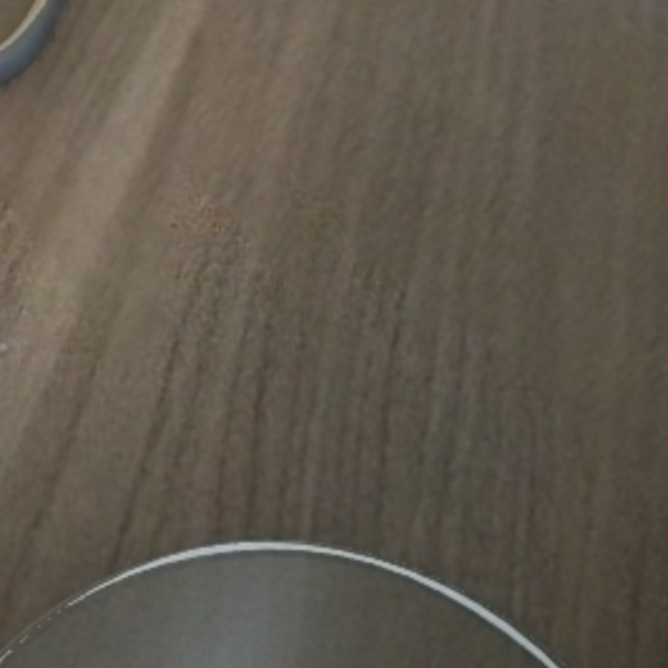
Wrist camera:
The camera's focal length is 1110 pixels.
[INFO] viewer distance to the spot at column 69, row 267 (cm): 24.7
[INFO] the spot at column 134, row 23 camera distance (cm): 29.2
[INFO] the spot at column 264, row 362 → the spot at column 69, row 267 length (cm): 5.0
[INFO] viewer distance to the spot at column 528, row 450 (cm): 23.6
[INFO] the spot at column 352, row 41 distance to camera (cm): 29.6
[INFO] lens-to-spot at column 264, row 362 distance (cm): 24.0
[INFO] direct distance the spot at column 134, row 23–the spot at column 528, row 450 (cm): 15.2
